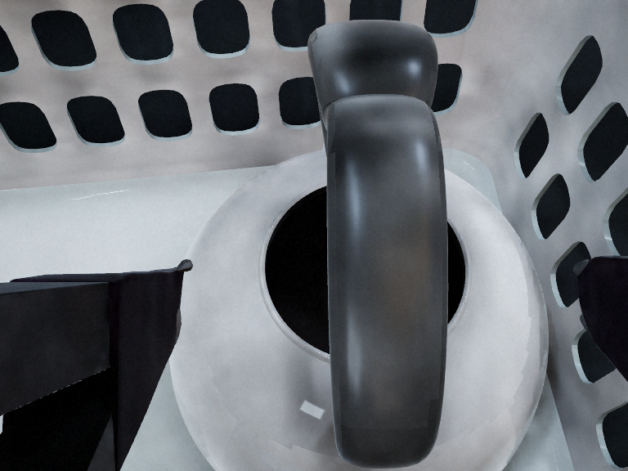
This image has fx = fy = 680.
L/R of the surface at (218,424) w.r.t. gripper - left
the surface at (218,424) distance from lens - 7 inches
end effector proximity winner the surface at (371,111) vs the surface at (568,64) - the surface at (371,111)
